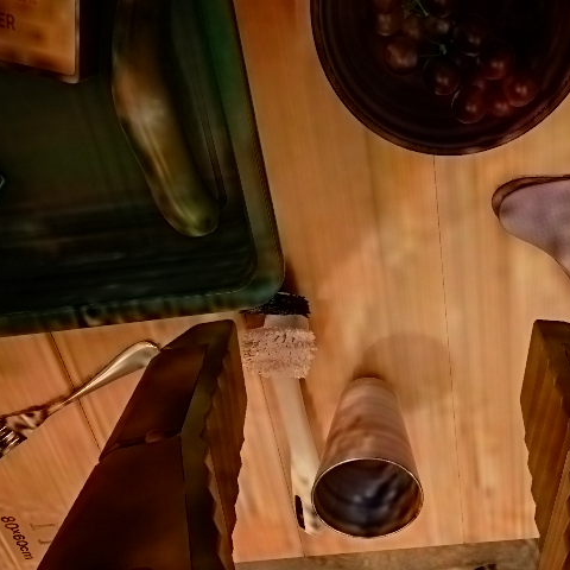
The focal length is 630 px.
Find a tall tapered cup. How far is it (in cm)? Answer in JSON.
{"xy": [360, 437], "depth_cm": 41.6}
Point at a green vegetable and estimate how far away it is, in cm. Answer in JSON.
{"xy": [198, 210], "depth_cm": 39.5}
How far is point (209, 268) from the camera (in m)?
0.40
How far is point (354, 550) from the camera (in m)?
0.58
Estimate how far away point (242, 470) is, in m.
0.54
